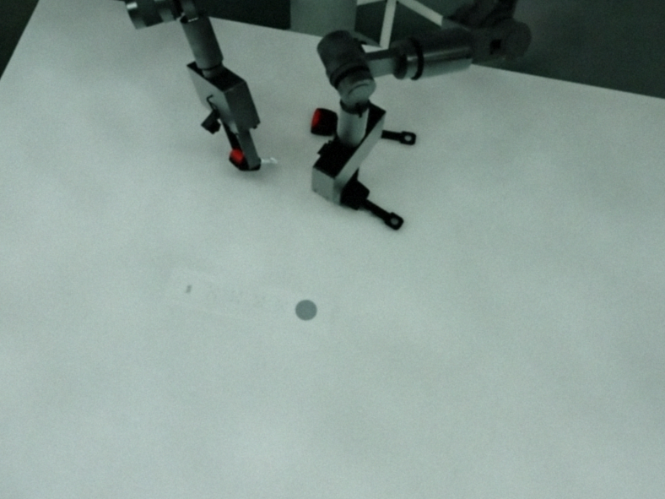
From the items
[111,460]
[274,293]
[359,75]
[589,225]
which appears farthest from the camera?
[589,225]

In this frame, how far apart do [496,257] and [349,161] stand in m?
0.353

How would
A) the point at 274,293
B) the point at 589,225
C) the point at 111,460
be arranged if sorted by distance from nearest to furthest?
1. the point at 111,460
2. the point at 274,293
3. the point at 589,225

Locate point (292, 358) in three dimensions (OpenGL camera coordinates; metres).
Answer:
(-0.070, -0.187, -1.276)

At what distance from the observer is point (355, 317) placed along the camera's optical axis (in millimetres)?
1310

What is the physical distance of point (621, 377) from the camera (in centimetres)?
128.8

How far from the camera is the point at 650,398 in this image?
127.6 centimetres

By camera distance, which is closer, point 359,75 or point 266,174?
point 359,75

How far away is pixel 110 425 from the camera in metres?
1.217

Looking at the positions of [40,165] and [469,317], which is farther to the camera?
[40,165]

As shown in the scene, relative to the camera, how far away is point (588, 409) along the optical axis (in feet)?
4.145

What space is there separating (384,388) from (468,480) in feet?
0.647

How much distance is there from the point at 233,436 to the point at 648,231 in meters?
0.856

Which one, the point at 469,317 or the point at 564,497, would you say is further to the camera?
the point at 469,317

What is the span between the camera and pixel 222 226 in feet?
4.498

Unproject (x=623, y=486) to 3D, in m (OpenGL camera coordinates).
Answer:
(0.470, -0.382, -1.215)

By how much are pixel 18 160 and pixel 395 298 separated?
0.773 m

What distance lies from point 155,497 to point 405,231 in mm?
630

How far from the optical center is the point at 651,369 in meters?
1.296

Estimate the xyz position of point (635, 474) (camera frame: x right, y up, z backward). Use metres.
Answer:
(0.494, -0.365, -1.224)

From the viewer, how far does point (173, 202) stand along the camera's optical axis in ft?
4.551

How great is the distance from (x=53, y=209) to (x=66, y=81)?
297mm

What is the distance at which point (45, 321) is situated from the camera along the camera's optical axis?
4.209 ft
